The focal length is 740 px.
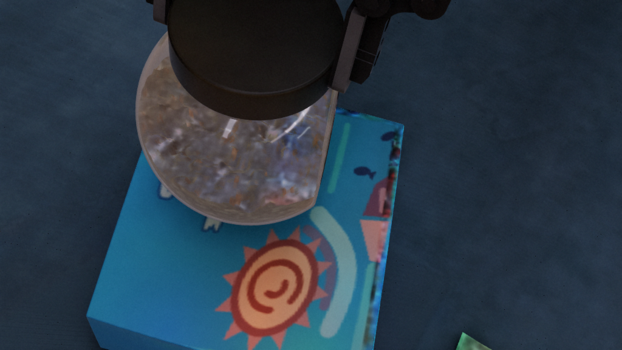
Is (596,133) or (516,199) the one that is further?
(596,133)

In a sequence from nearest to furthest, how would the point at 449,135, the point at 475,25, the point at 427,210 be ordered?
the point at 427,210 < the point at 449,135 < the point at 475,25

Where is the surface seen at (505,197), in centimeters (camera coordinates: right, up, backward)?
(12.3, -1.4, -47.1)

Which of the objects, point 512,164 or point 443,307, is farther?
point 512,164

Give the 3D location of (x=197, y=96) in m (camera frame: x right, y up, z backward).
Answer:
(-0.042, 0.029, -0.275)

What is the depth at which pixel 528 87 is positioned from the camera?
517 millimetres

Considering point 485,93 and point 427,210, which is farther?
point 485,93

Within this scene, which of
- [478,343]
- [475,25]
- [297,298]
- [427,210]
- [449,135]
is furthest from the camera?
[475,25]

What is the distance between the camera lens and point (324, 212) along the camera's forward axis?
1.295ft

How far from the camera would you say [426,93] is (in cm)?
50.5

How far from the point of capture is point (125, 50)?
498 mm

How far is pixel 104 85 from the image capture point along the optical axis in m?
0.482

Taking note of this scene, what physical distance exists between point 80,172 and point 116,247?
0.095m

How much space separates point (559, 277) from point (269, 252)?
184 millimetres

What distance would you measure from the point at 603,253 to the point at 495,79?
0.139 meters

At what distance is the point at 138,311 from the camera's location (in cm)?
35.8

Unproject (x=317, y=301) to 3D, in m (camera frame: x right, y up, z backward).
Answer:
(0.003, -0.063, -0.369)

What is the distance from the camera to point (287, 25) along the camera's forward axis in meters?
0.279

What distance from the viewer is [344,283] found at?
0.376 meters

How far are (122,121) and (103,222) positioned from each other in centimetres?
7.1

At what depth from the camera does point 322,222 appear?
39.2 centimetres

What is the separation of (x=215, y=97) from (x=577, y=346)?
0.902ft

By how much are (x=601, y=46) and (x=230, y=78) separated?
0.374m
